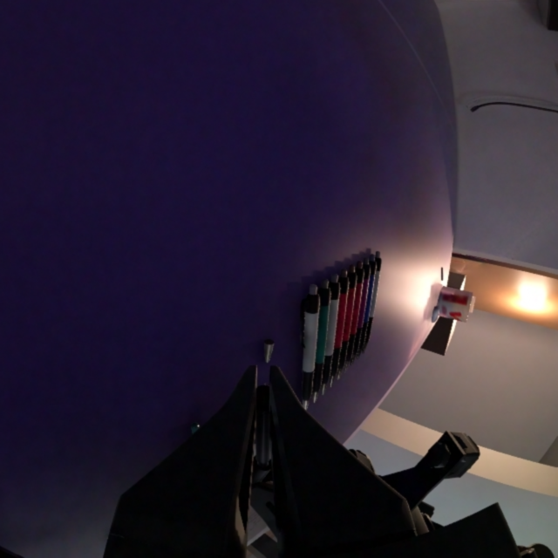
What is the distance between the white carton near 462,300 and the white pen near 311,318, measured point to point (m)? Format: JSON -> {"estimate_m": 0.88}
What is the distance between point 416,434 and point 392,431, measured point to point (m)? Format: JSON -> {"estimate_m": 0.17}
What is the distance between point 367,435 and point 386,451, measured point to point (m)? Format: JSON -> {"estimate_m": 0.18}
